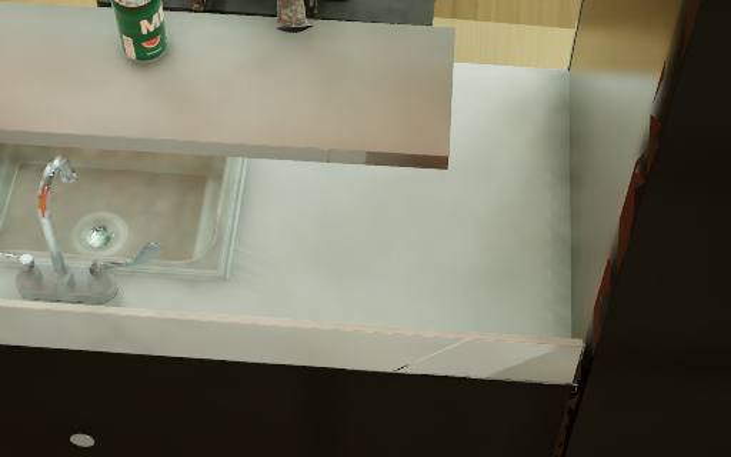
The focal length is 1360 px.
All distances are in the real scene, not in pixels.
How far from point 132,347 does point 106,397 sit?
0.166 meters

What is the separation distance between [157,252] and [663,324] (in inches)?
28.61

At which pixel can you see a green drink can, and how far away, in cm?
(147, 14), 156.5 cm

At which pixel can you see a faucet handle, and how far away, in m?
[147,249], 1.975 m

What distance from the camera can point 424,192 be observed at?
2167mm

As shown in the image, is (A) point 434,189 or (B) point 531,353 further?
(A) point 434,189

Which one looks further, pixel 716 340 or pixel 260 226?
pixel 260 226

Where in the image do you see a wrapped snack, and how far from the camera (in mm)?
[293, 16], 1622 mm

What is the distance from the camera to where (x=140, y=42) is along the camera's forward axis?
159.8cm

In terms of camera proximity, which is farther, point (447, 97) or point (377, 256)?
point (377, 256)

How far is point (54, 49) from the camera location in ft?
5.405

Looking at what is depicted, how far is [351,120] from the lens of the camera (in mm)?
1594

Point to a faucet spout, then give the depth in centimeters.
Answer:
(57, 259), 196.7 centimeters

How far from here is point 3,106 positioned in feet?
5.251

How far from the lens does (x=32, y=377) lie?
206.6 cm

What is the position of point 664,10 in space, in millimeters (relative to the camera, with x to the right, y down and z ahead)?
(316, -230, 1434)

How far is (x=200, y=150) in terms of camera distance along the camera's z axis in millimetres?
1589

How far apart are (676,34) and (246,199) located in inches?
34.85

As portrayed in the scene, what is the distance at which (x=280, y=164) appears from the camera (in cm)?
219.5

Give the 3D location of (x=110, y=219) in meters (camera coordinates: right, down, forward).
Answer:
(-0.425, -0.015, 2.269)

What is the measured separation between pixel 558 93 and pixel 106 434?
0.939m
